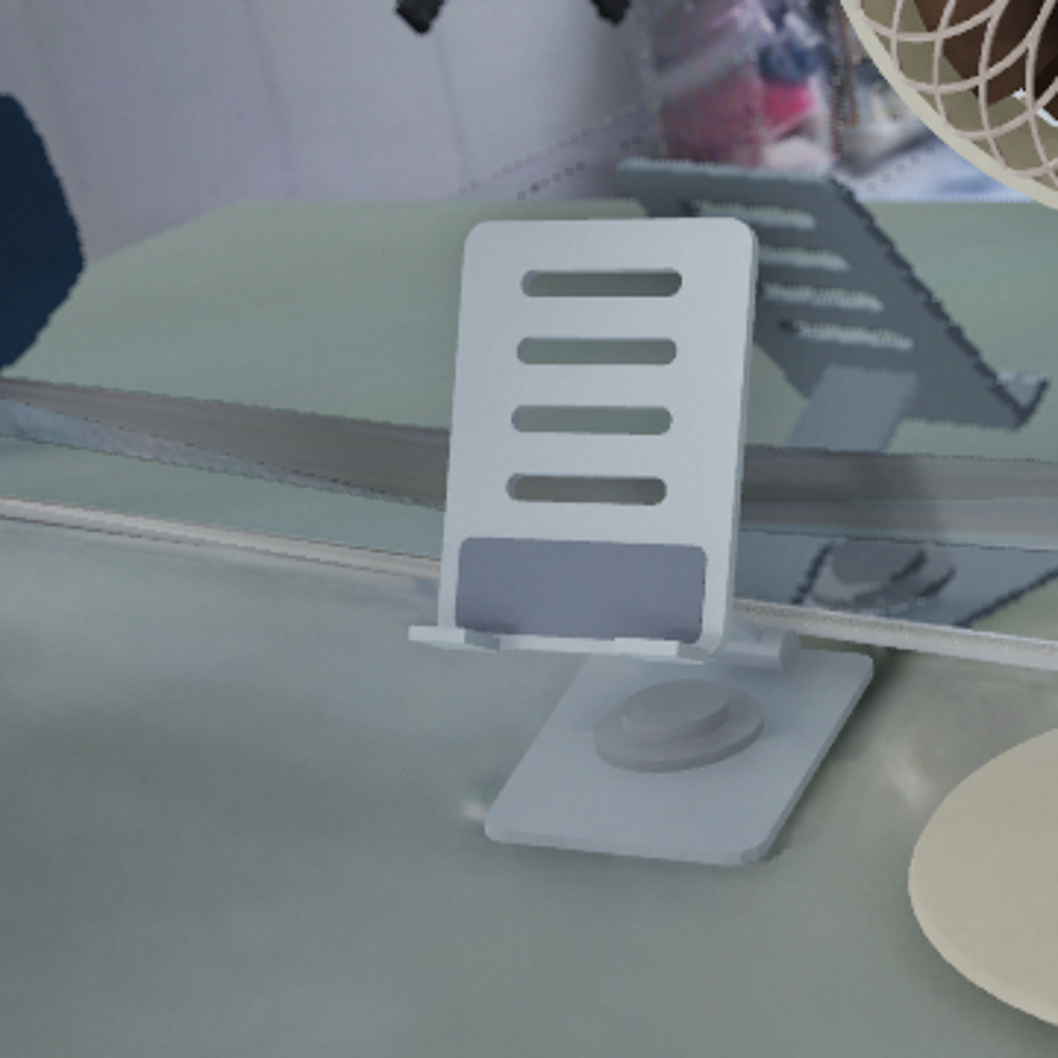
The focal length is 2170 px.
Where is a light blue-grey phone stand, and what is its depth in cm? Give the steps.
Pixel: (683, 771)
Opposite edges: (640, 221), (640, 855)
Span in pixels = 855 - 221 = 634 px
True span ≈ 13.3 cm
Distance = focal length * true span / span in pixels = 2170 * 13.3 / 634 = 45.5 cm
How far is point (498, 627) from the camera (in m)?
0.460
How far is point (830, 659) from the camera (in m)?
0.506
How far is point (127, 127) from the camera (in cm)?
58.7
